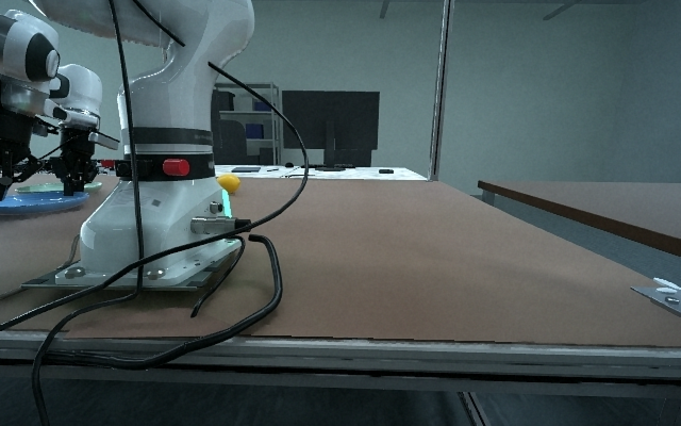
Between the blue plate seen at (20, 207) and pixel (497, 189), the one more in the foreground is the blue plate seen at (20, 207).
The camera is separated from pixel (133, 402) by 108.6 centimetres.
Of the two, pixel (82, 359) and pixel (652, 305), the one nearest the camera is pixel (82, 359).
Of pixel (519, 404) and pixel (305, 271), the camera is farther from pixel (519, 404).
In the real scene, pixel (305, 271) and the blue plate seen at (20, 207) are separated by 70.8 centimetres, point to point.
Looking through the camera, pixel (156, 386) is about 115.8 centimetres away.
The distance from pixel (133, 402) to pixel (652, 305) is 146.2 centimetres.
